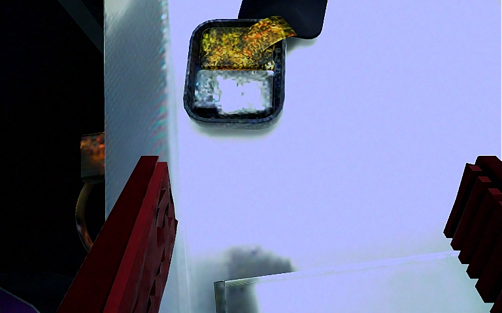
Prompt: How far away from the fingertips is the orange electronic component at (x=87, y=143)?
A. 21.0 cm
B. 10.0 cm
Response: A. 21.0 cm

Prompt: How far away from the fingertips is the surface at (x=467, y=70)?
A. 10.4 cm
B. 7.2 cm
Response: A. 10.4 cm

Prompt: How far away from the fingertips is the surface at (x=146, y=87)?
A. 11.1 cm
B. 4.0 cm
C. 6.7 cm
D. 18.5 cm
Response: A. 11.1 cm

Prompt: How far away from the fingertips is the surface at (x=242, y=164)?
A. 3.4 cm
B. 2.0 cm
C. 6.0 cm
D. 1.1 cm
Response: C. 6.0 cm

